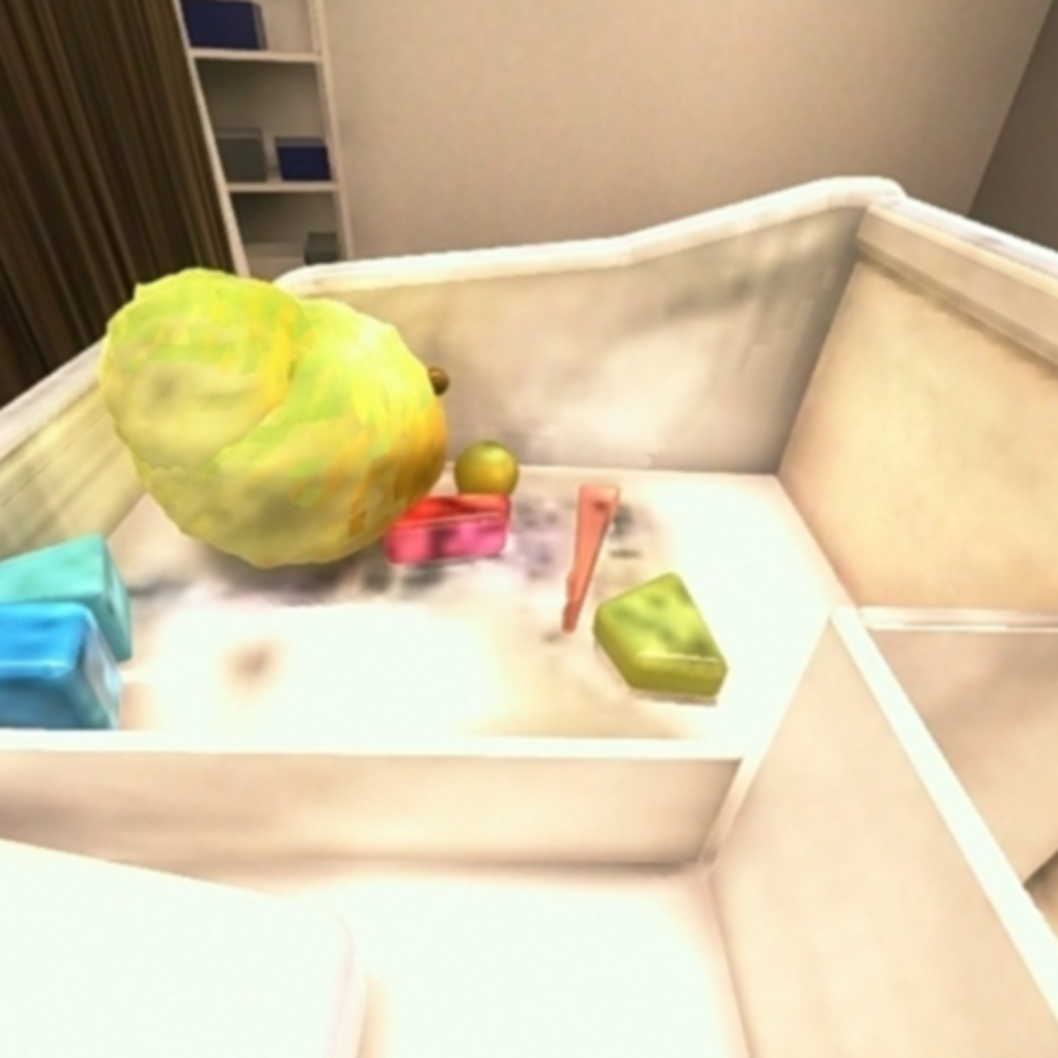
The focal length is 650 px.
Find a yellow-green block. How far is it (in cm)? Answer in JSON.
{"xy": [643, 654], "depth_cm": 9.2}
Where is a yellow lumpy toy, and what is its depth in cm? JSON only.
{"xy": [265, 435], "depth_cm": 9.2}
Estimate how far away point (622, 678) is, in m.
0.097
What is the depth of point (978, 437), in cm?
8.8
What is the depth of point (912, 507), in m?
0.101
